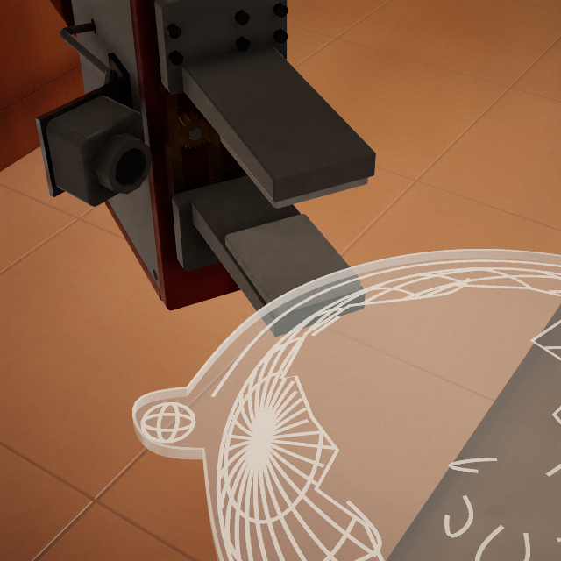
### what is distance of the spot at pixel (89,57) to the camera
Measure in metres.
about 0.302m

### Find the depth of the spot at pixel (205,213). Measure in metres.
about 0.293m

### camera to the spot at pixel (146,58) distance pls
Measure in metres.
about 0.278m

